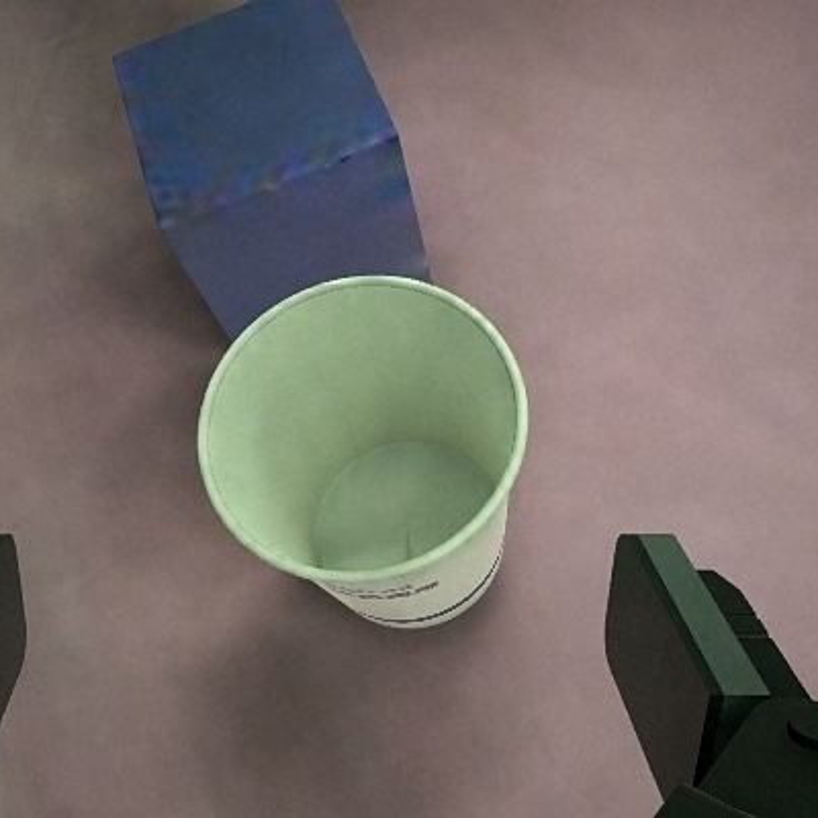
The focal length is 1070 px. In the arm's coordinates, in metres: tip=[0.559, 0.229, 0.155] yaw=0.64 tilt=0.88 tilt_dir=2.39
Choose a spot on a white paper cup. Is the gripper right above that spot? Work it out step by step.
White paper cup: at (393, 444)
Spot straight below the gripper: (432, 718)
Gap right in the picture ≈ -0.007 m
Gap up in the picture ≈ 0.078 m
Picture right, in the arm's axes = (cos(yaw), sin(yaw)) = (cos(0.64), sin(0.64)) = (0.802, 0.597)
Picture up, in the arm's axes = (-sin(yaw), cos(yaw)) = (-0.597, 0.802)
Move = gap right × picture right + gap up × picture up = -0.007 × (0.802, 0.597) + 0.078 × (-0.597, 0.802) = (-0.052, 0.058) m
Target = tip + move = (0.559, 0.229) + (-0.052, 0.058) = (0.507, 0.287) m
Distance to move = √((-0.052)² + 0.058²) = 0.078 m
Lined up (within 0.02 m)? 0.078 ≥ 0.02, so no
